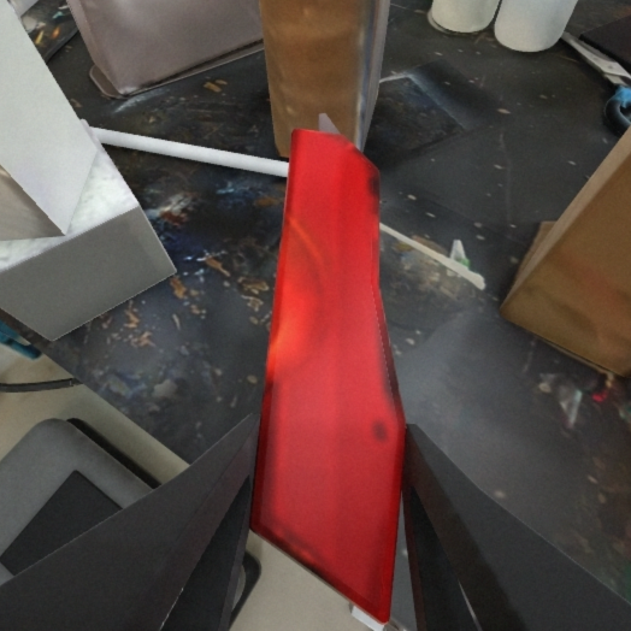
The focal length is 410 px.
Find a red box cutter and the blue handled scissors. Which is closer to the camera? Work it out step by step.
Red box cutter: pixel (330, 520), depth ≈ 9.4 cm
Blue handled scissors: pixel (621, 81), depth ≈ 35.4 cm
Compare the depths: 9.4 < 35.4
Answer: red box cutter
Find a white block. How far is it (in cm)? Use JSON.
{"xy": [75, 270], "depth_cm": 20.9}
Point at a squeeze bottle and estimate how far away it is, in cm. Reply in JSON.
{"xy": [525, 4], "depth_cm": 34.8}
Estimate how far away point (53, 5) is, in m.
0.421
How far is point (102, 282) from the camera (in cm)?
22.7
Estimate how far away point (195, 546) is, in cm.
6.2
